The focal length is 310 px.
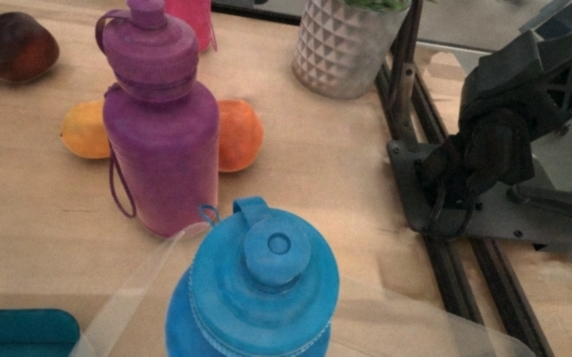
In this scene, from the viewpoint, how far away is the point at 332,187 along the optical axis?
1.170 ft

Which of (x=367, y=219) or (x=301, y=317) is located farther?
(x=367, y=219)

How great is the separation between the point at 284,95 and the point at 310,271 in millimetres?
374

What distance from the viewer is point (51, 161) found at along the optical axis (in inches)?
12.26

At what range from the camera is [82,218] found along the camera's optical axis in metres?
0.283

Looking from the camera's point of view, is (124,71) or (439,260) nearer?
(124,71)

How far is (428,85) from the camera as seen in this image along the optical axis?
1.715 feet

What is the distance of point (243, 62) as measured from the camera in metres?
0.466

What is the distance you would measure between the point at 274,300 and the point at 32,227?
0.283 m

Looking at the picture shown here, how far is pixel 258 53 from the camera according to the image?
487mm

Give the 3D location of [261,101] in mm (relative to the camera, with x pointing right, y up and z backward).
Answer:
(-33, 103, -422)

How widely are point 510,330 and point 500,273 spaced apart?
51 mm

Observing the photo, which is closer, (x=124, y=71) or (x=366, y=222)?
(x=124, y=71)

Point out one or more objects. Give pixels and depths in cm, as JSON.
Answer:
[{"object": "purple bottle", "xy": [176, 175], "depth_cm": 20.8}]

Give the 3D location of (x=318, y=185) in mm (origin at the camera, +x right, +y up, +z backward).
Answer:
(37, -8, -355)

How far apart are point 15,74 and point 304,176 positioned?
0.338 m

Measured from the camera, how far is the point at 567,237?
34.2cm

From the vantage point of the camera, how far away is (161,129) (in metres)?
0.184
